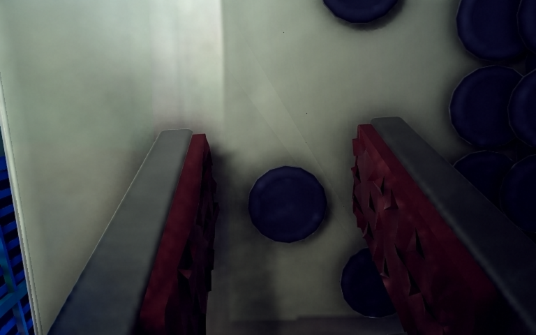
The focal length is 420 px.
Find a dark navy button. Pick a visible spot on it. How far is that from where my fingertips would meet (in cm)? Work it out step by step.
Where the fingertips would meet: at (283, 172), depth ≈ 7.3 cm
Dark navy button: at (284, 204), depth ≈ 7.9 cm
Forward = object depth − fingertip depth = 7.9 − 7.3 = 0.6 cm
Right of the fingertips ≈ 0.0 cm
Down from the fingertips ≈ 0.6 cm
Distance = √(forward² + right² + down²) = √(0.6² + 0.0² + 0.6²) = 0.8 cm
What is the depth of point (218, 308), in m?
0.09
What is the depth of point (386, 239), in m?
0.06
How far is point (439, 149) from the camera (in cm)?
8.2
